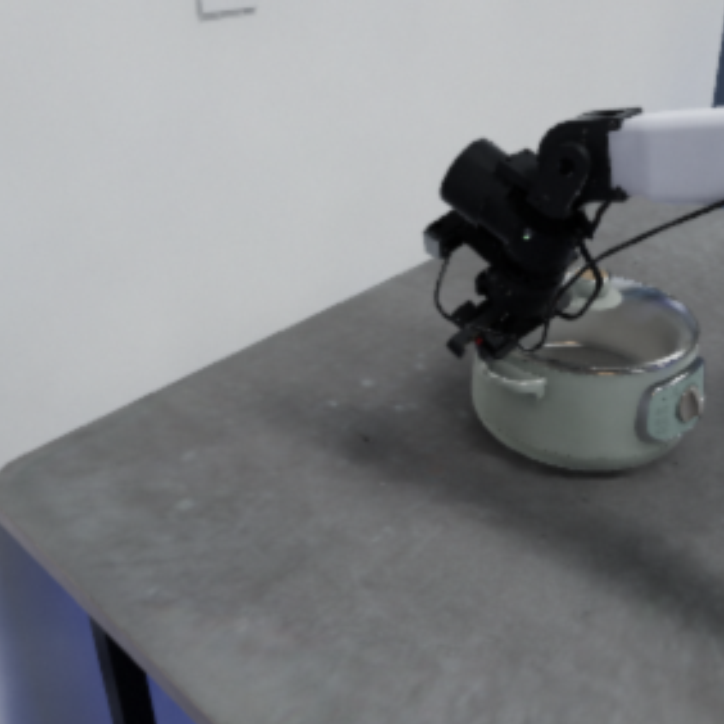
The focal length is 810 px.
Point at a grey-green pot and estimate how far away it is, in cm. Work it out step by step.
Pixel: (591, 422)
Edges: (478, 414), (703, 403)
Size in the image = √((703 - 478)² + (414 - 403)²) = 225 px
True size ≈ 23.6 cm
Depth = focal length · true size / size in the image = 810 · 23.6 / 225 = 85.0 cm
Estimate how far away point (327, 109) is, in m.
1.148
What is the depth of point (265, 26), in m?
1.029
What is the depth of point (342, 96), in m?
1.164
